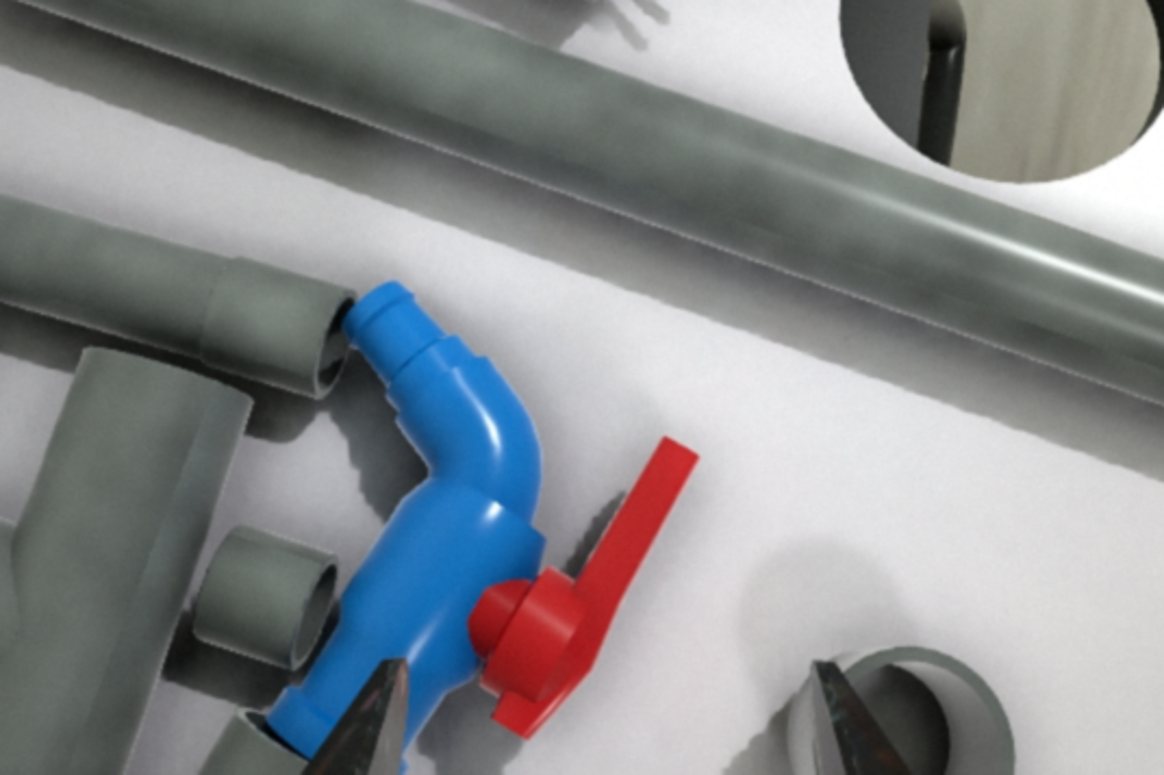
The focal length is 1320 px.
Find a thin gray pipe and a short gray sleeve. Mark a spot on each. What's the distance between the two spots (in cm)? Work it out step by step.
Thin gray pipe: at (292, 331), depth: about 24.5 cm
Short gray sleeve: at (952, 678), depth: about 22.4 cm
Offset in the image plane: about 13.1 cm
Depth offset = 24.5 - 22.4 = 2.1 cm
Straight-line distance = sqrt(offset in the image plane^2 + depth offset^2) = sqrt(13.1^2 + 2.1^2) = 13.3 cm
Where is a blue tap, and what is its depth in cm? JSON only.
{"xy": [459, 593], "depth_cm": 22.7}
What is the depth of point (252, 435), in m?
0.26
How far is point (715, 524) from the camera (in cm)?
25.8
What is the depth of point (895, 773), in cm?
13.4
